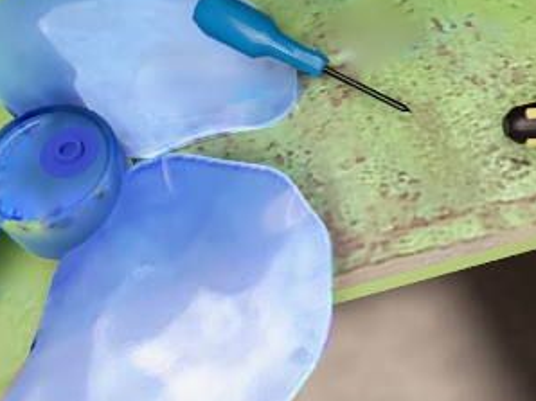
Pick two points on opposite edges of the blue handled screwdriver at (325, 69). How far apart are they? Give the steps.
Real size ≈ 15.0 cm
Endpoints: (196, 4), (411, 112)
Size in the image = √((411 - 196)² + (112 - 4)²) = 241 px
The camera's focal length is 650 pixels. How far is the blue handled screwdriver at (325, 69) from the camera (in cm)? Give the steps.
Distance from the camera = focal length × real size / size in the image = 650 × 15.0 / 241 = 40.5 cm
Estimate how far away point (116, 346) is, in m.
0.317
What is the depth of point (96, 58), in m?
0.405
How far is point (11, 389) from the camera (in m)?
0.316
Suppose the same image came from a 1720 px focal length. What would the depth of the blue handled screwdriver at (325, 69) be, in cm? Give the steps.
Distance from the camera = focal length × real size / size in the image = 1720 × 15.0 / 241 = 107.1 cm
